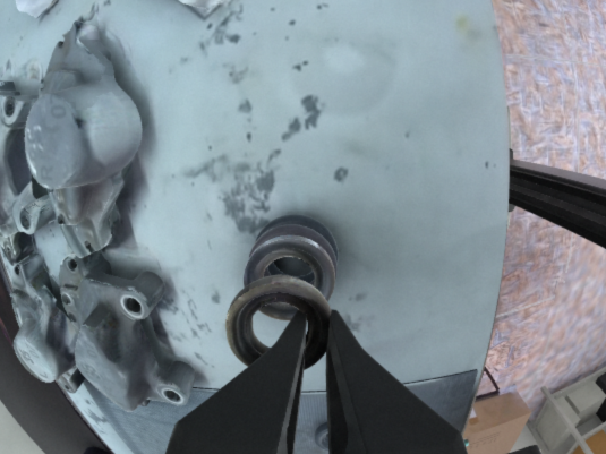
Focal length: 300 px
Prompt: How much greater is the camera distance to the spot at pixel (x=511, y=420) than to the spot at pixel (x=571, y=205) (centimeters)? Reply in plain English.
Response: Roughly 44.8 centimeters farther from the camera.

Prompt: The grey brake caliper at pixel (x=96, y=116) and the large black rubber seal at pixel (x=316, y=308): distance (centimeters)? Reply in plain English.
Response: That's roughly 12.3 centimeters.

Prompt: I need to know which of the spot at pixel (x=145, y=413) and the spot at pixel (x=79, y=122) is farther from the camera. Reply in plain English.
Response: My answer is the spot at pixel (x=145, y=413).

Prompt: Need depth of the grey brake caliper at pixel (x=96, y=116) from the camera. Use centimeters. Reply in plain English.
Response: The camera is 10.6 centimeters from the grey brake caliper at pixel (x=96, y=116).

Prompt: How much distance separates the camera from the large black rubber seal at pixel (x=316, y=308) (centimeters)? Reply in plain English.
Response: Roughly 10.4 centimeters.

Prompt: What margin of depth does the spot at pixel (x=16, y=168) have over the spot at pixel (x=97, y=147) (centimeters)? Reply in plain English.
Response: by 2.4 centimeters

Prompt: how far the spot at pixel (x=16, y=168) from the spot at pixel (x=571, y=205)
Use centimeters. Reply in plain English.
Response: Around 73.4 centimeters.

Prompt: Say whether the spot at pixel (x=122, y=160) is located less than 20 centimeters from the camera that shot this. Write 1 for yes and 0 for no.
Response: 1

